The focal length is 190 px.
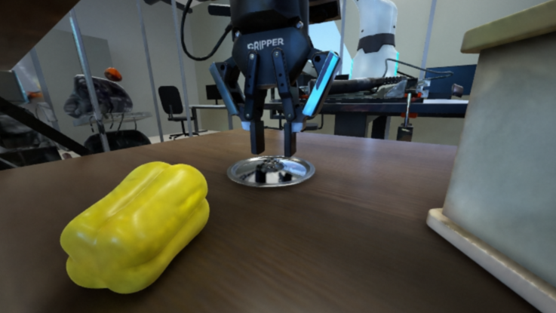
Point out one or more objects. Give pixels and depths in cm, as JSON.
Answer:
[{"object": "yellow bell pepper", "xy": [106, 232], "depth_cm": 7.1}, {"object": "silver pot lid", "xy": [290, 168], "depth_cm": 21.8}]

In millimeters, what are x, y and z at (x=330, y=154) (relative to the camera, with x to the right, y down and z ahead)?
(77, -2, 281)

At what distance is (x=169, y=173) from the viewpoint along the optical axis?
10.3 centimetres

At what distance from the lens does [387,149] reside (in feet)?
0.998

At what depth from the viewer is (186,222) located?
0.330 ft

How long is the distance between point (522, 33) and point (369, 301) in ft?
0.398

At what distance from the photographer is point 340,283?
0.086 meters

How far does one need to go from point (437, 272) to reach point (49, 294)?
0.173 metres

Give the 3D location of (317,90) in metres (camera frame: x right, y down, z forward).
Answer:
(0.036, -0.061, 0.176)

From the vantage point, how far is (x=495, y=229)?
0.091 metres

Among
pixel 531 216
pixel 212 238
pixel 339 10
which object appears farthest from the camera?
pixel 339 10

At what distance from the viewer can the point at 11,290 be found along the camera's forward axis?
0.087 metres

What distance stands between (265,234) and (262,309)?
4.3 centimetres

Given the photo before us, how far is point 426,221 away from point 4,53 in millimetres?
324

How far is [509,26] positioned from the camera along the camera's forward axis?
7.7 centimetres

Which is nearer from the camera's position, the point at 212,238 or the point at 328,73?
the point at 212,238

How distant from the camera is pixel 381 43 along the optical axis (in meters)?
0.607

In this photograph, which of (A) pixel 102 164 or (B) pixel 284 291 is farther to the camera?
(A) pixel 102 164
